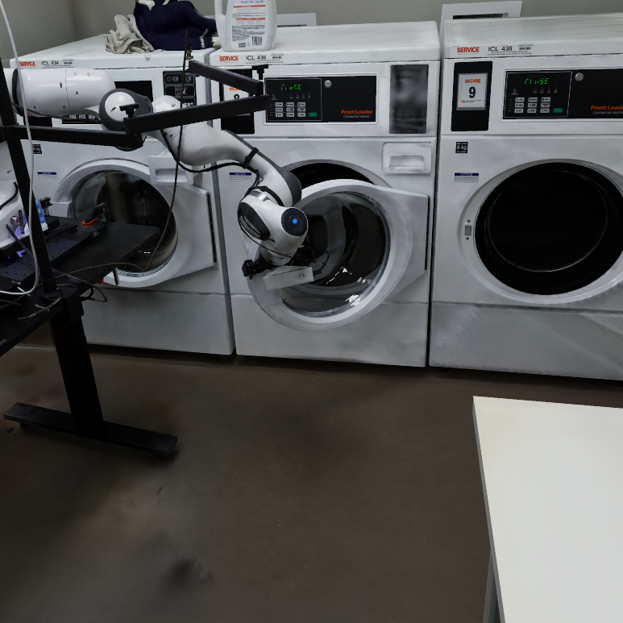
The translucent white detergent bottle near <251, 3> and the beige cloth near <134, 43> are 1.5 ft apart.
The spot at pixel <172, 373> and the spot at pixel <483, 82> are 4.8 ft apart.
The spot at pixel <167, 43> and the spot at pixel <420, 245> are 3.4 ft apart.
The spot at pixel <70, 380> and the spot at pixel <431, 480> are 3.7 ft apart.
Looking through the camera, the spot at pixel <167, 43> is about 6.5 ft away.
